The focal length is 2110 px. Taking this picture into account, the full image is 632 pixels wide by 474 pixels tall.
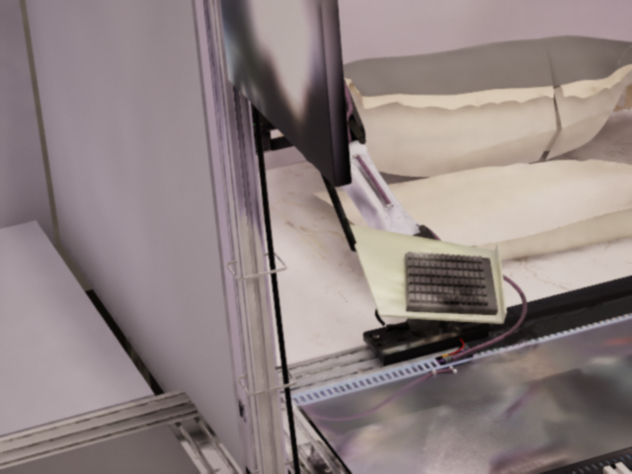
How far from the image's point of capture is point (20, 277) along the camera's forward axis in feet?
11.985

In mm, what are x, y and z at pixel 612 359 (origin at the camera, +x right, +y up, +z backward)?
(457, -190, -3250)

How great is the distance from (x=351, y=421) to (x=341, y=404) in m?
0.052

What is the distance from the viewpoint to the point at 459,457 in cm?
303.5

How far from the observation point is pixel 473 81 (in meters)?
3.687

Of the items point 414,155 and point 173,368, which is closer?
point 173,368

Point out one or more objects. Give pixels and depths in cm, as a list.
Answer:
- thin black strip (262, 171): 279.9 cm

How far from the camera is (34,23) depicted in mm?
3681

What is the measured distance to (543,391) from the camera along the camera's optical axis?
10.438ft

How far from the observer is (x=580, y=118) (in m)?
3.744

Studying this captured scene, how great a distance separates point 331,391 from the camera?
3.231 meters

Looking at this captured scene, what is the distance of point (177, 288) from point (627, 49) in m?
1.021

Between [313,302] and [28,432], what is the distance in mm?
560

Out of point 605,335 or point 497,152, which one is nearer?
point 605,335

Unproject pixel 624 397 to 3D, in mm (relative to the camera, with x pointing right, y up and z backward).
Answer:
(461, -240, -3148)

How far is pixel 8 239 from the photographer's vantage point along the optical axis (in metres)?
3.793

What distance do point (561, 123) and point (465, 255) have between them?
969mm

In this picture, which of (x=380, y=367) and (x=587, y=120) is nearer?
(x=380, y=367)
